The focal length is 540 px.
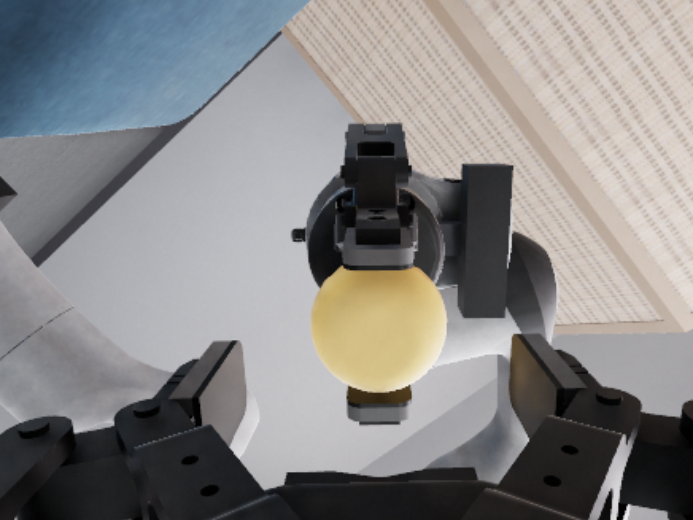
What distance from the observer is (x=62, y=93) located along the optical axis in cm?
55.0

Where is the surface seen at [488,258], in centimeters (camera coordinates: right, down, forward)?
(8.4, -0.1, 31.0)

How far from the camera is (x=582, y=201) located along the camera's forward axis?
1079 mm

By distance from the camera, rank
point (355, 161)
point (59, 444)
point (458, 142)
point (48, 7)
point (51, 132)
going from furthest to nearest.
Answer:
point (458, 142) > point (51, 132) > point (48, 7) > point (355, 161) > point (59, 444)

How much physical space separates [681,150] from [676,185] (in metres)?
0.07

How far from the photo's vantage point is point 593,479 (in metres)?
0.07

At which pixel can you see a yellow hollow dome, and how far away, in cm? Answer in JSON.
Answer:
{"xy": [369, 337], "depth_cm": 16.5}

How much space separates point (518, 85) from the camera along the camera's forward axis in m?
1.02

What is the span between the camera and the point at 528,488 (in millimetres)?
69

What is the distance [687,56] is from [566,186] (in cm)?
30.2

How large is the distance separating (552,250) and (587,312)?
20.5 cm

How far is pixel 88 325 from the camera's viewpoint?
57.0 centimetres

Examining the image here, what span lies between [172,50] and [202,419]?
62.8 cm

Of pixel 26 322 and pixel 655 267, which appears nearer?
pixel 26 322

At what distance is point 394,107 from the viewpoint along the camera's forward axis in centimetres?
131.6

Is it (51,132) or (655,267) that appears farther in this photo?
(655,267)

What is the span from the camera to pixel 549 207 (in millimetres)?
1166

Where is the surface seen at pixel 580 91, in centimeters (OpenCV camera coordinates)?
(44.5, -31.7, 100.4)
